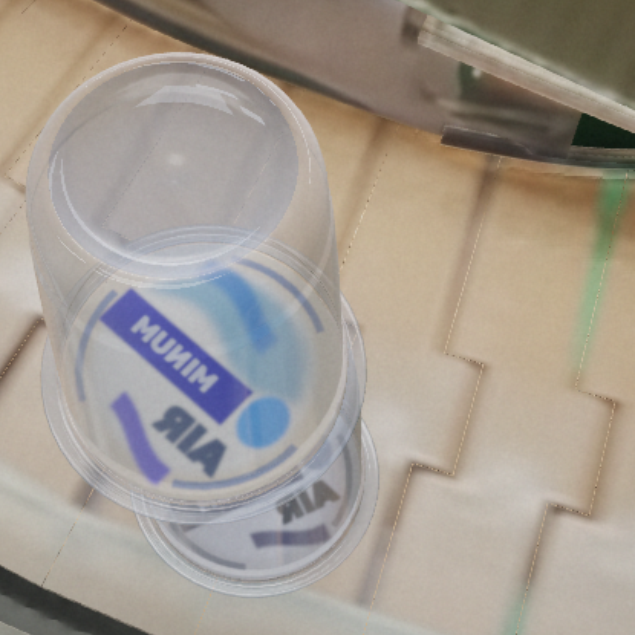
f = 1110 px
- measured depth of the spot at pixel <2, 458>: 302 mm
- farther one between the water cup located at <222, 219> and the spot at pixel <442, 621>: the spot at pixel <442, 621>
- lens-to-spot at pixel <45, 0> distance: 371 mm
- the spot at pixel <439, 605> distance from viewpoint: 290 mm
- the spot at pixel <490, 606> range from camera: 290 mm
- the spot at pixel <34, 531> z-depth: 294 mm
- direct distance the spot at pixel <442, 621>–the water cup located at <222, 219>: 163 mm
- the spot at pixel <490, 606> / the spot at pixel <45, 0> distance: 239 mm
